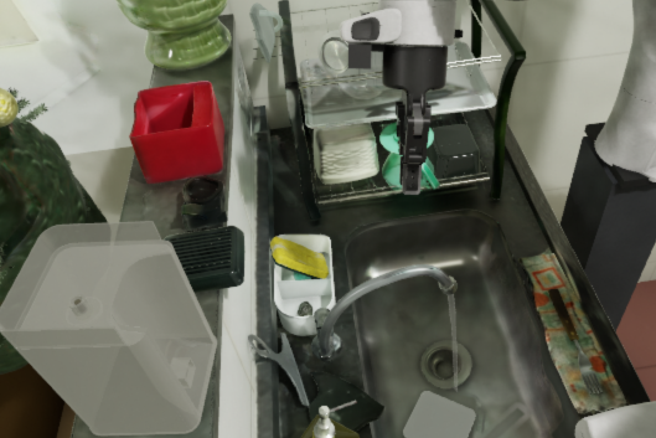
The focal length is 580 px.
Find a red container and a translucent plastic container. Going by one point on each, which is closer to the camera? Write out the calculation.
Red container: pixel (166, 124), depth ≈ 90.2 cm
Translucent plastic container: pixel (115, 364), depth ≈ 48.2 cm
Depths: 48.2 < 90.2
Closer to the camera: translucent plastic container
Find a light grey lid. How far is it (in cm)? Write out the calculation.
Pixel: (429, 413)
Edges: (413, 412), (467, 437)
Size in pixels = √((467 − 413)² + (437 − 412)²) = 60 px
True size ≈ 10.4 cm
Distance from the camera = focal length × true size / size in pixels = 580 × 10.4 / 60 = 100.5 cm
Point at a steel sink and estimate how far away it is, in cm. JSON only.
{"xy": [455, 236], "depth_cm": 125.3}
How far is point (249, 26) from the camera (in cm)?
123.5
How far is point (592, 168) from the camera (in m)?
1.124
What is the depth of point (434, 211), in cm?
120.1
